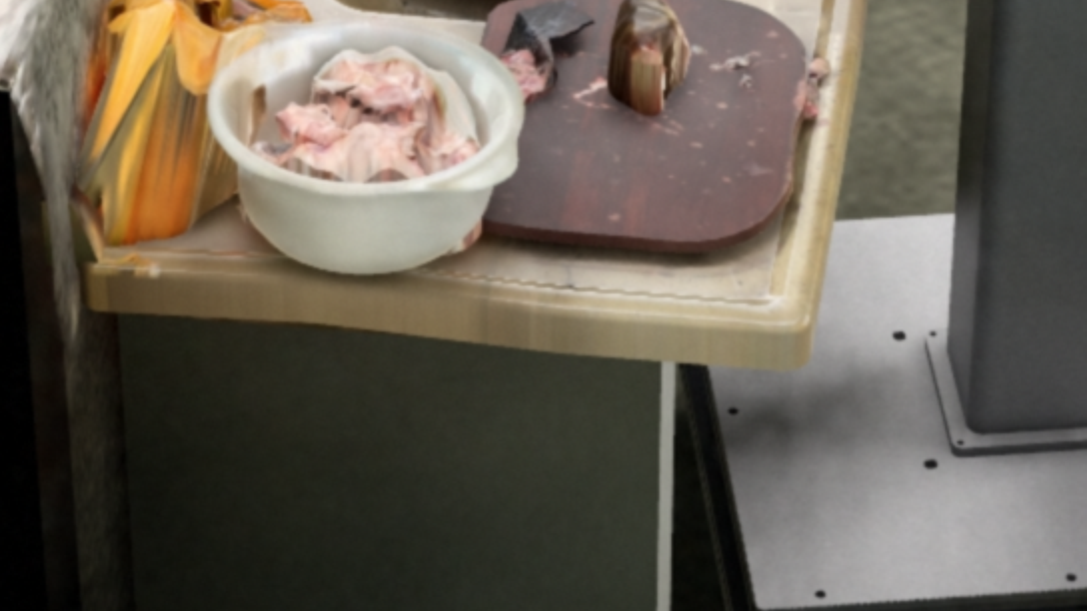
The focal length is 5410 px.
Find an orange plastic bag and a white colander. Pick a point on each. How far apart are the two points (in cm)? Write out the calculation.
Orange plastic bag: pixel (138, 114), depth ≈ 442.1 cm
White colander: pixel (376, 212), depth ≈ 434.3 cm
Gap in the image plane ≈ 20.9 cm
Depth gap = 442.1 - 434.3 = 7.8 cm
Straight-line distance = √(gap in the image plane² + depth gap²) = √(20.9² + 7.8²) = 22.3 cm
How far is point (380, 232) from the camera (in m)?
4.36
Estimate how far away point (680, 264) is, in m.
4.41
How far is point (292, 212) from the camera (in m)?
4.37
